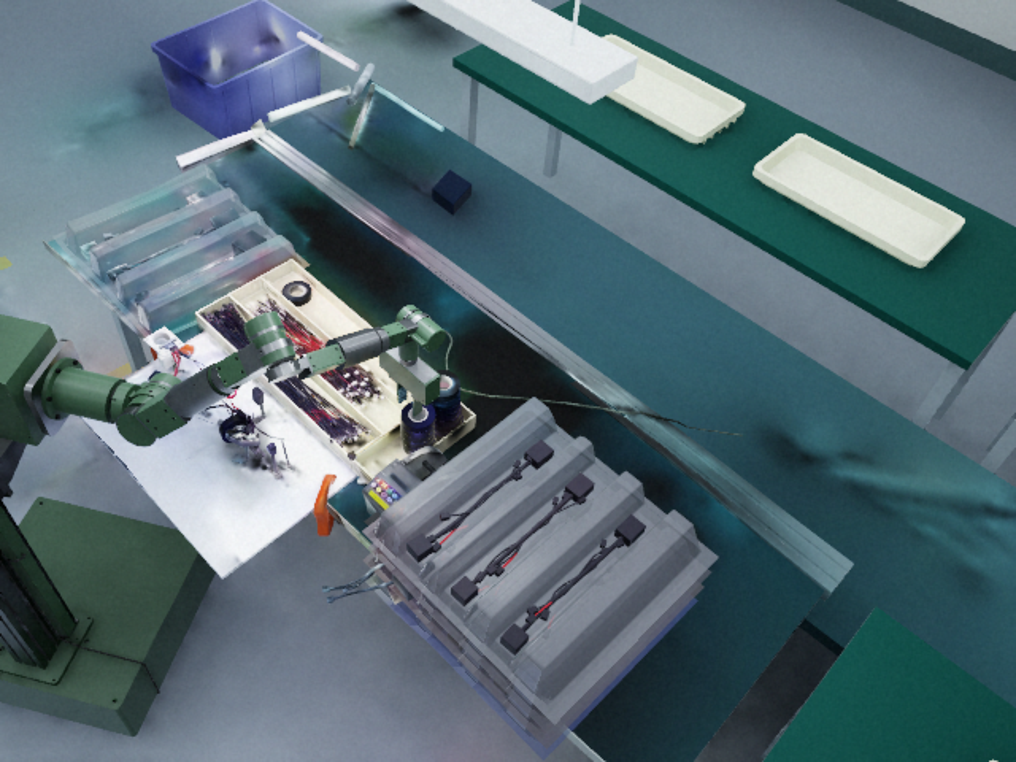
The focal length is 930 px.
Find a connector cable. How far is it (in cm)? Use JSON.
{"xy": [511, 640], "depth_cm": 165.7}
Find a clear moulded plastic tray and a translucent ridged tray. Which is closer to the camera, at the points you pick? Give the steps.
Clear moulded plastic tray: at (156, 277), depth ≈ 241.1 cm
Translucent ridged tray: at (648, 569), depth ≈ 173.6 cm
Compare the depths: 173.6 < 241.1
Answer: translucent ridged tray
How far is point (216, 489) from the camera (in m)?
2.072
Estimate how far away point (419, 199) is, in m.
3.063
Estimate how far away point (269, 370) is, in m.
1.620
